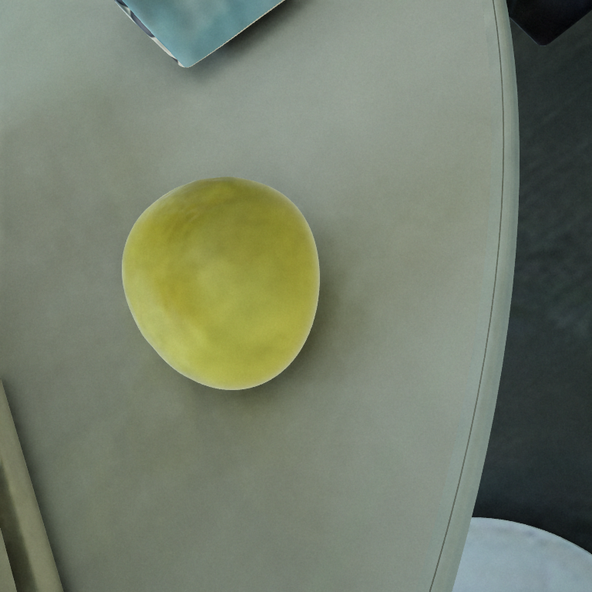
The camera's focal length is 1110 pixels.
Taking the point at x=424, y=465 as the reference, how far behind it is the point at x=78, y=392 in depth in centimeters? 7.4 cm
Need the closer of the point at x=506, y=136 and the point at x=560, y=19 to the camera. The point at x=506, y=136
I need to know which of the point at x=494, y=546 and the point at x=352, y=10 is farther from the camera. The point at x=494, y=546
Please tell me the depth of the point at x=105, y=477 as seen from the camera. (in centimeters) 32.6 cm
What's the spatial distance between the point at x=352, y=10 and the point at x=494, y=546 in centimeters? 112.7 cm
